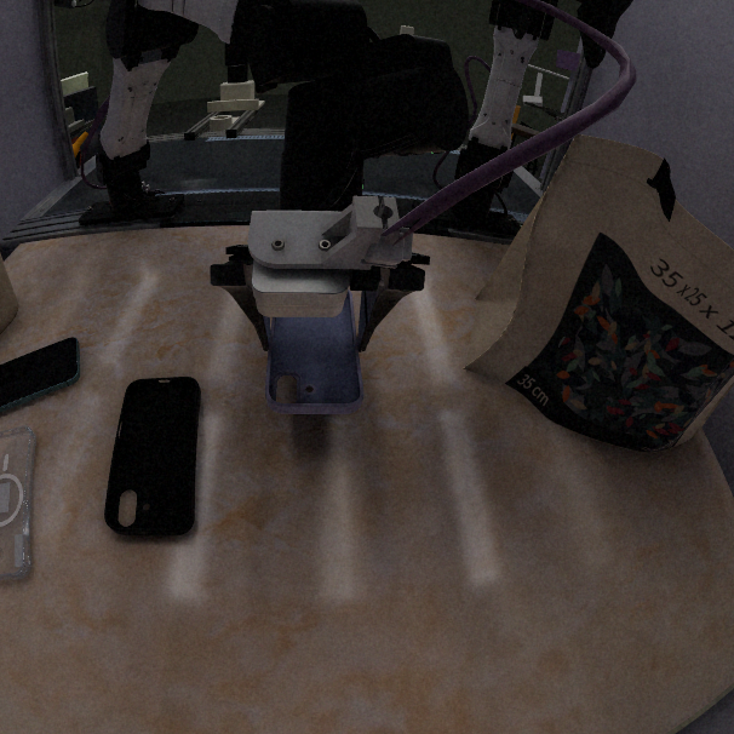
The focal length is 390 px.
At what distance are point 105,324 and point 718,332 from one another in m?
0.616

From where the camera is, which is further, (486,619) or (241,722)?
(486,619)

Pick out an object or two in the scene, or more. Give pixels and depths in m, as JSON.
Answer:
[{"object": "black phone case", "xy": [148, 456], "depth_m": 0.288}, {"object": "lilac phone case", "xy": [339, 385], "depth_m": 0.310}, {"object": "tote bag", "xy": [688, 328], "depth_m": 0.235}]

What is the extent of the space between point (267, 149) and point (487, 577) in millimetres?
944

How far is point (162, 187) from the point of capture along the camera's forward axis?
644 millimetres

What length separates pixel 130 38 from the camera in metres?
0.234

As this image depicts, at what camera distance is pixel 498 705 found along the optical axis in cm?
18.9

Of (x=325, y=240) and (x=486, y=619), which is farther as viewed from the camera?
(x=486, y=619)

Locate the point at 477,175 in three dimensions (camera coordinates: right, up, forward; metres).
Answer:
(0.035, 0.060, 0.108)

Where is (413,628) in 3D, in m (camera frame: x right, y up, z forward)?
(0.034, -0.185, 0.230)

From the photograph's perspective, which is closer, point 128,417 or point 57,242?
point 128,417

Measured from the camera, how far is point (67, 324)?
0.381m

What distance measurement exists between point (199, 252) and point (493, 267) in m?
0.435

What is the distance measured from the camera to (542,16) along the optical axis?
0.341 m

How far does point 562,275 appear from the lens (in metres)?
0.304

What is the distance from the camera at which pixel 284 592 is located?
0.238 metres

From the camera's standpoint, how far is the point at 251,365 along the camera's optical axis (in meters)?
0.374

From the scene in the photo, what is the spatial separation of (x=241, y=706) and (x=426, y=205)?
30.2cm
